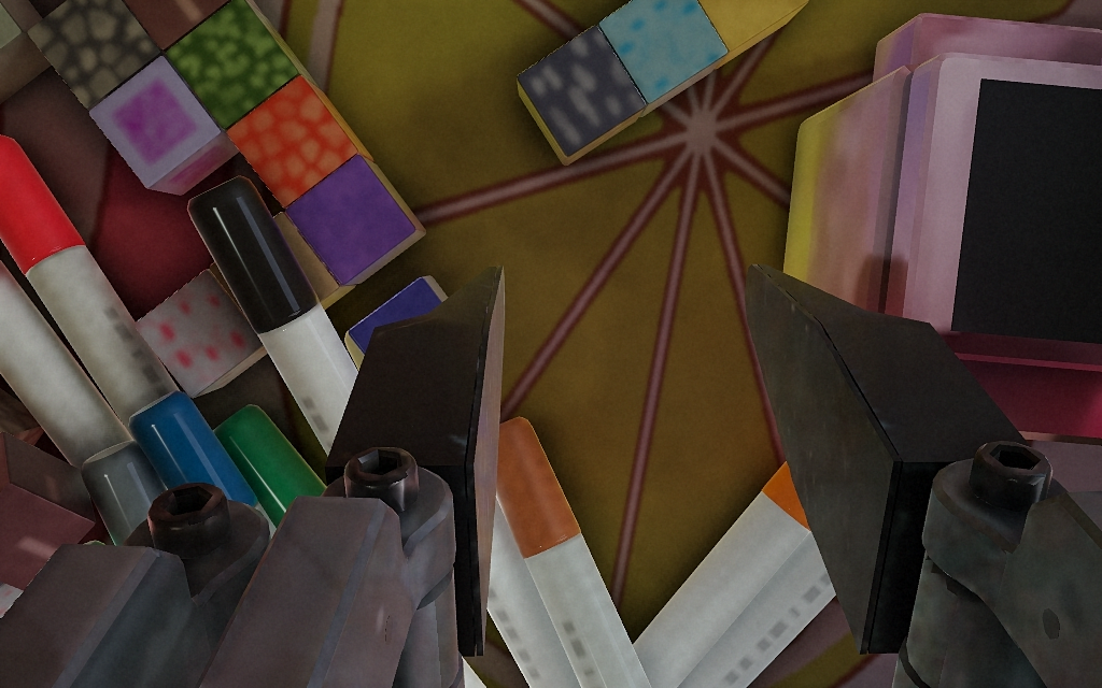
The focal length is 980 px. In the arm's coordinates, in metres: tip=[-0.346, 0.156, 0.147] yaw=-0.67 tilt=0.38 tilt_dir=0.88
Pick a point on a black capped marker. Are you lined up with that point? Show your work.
Black capped marker: pixel (318, 353)
Spot straight below the gripper: (591, 276)
Error right in the image ≈ -0.056 m
Error up in the image ≈ -0.014 m
Image right, in the arm's axes = (cos(yaw), sin(yaw)) = (cos(-0.67), sin(-0.67)) = (0.784, -0.621)
Image up, in the arm's axes = (-sin(yaw), cos(yaw)) = (0.621, 0.784)
Move = error right * image right + error up * image up = -0.056 * (0.784, -0.621) + (-0.014) * (0.621, 0.784) = (-0.053, 0.024) m
Target = tip + move = (-0.346, 0.156) + (-0.053, 0.024) = (-0.399, 0.180) m
Length of the move = sqrt((-0.053)^2 + 0.024^2) = 0.058 m
Lined up (within 0.02 m)? 0.058 >= 0.02, so no
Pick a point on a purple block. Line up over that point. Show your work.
Purple block: pixel (342, 205)
Spot straight below the gripper: (591, 276)
Error right in the image ≈ -0.053 m
Error up in the image ≈ 0.015 m
Image right, in the arm's axes = (cos(yaw), sin(yaw)) = (cos(-0.67), sin(-0.67)) = (0.784, -0.621)
Image up, in the arm's axes = (-sin(yaw), cos(yaw)) = (0.621, 0.784)
Move = error right * image right + error up * image up = -0.053 * (0.784, -0.621) + 0.015 * (0.621, 0.784) = (-0.032, 0.045) m
Target = tip + move = (-0.346, 0.156) + (-0.032, 0.045) = (-0.378, 0.201) m
Length of the move = sqrt((-0.032)^2 + 0.045^2) = 0.055 m
Lined up before moving (within 0.02 m)? 0.055 >= 0.02, so no
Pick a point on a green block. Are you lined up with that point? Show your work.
Green block: pixel (208, 58)
Spot straight below the gripper: (591, 276)
Error right in the image ≈ -0.079 m
Error up in the image ≈ 0.046 m
Image right, in the arm's axes = (cos(yaw), sin(yaw)) = (cos(-0.67), sin(-0.67)) = (0.784, -0.621)
Image up, in the arm's axes = (-sin(yaw), cos(yaw)) = (0.621, 0.784)
Move = error right * image right + error up * image up = -0.079 * (0.784, -0.621) + 0.046 * (0.621, 0.784) = (-0.033, 0.085) m
Target = tip + move = (-0.346, 0.156) + (-0.033, 0.085) = (-0.379, 0.241) m
Length of the move = sqrt((-0.033)^2 + 0.085^2) = 0.091 m
Lined up (within 0.02 m)? 0.091 >= 0.02, so no
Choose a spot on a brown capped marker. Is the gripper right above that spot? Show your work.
Brown capped marker: pixel (592, 647)
Spot straight below the gripper: (591, 276)
Error right in the image ≈ -0.002 m
Error up in the image ≈ -0.078 m
Image right, in the arm's axes = (cos(yaw), sin(yaw)) = (cos(-0.67), sin(-0.67)) = (0.784, -0.621)
Image up, in the arm's axes = (-sin(yaw), cos(yaw)) = (0.621, 0.784)
Move = error right * image right + error up * image up = -0.002 * (0.784, -0.621) + (-0.078) * (0.621, 0.784) = (-0.050, -0.060) m
Target = tip + move = (-0.346, 0.156) + (-0.050, -0.060) = (-0.396, 0.096) m
Length of the move = sqrt((-0.050)^2 + (-0.060)^2) = 0.078 m
Lined up (within 0.02 m)? 0.078 >= 0.02, so no
